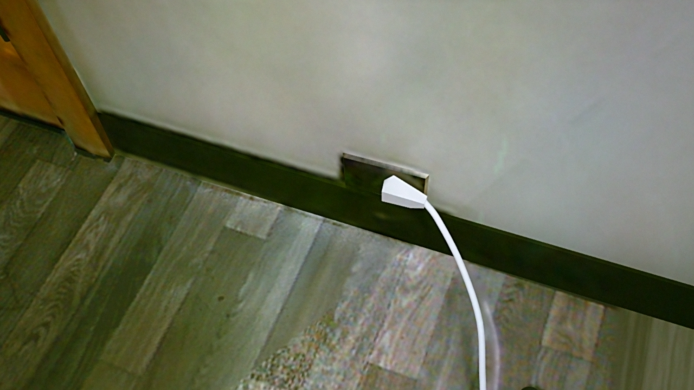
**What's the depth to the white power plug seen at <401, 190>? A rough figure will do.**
Roughly 0.87 m from the viewpoint.

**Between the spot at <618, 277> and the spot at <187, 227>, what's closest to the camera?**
That would be the spot at <618, 277>.

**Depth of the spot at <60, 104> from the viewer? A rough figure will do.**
1.01 m.

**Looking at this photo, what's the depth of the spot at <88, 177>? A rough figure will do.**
It's 1.09 m away.

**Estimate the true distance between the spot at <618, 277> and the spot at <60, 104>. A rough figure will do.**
It comes to 0.80 m.

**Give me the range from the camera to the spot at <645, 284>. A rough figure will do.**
The spot at <645, 284> sits about 0.88 m away.

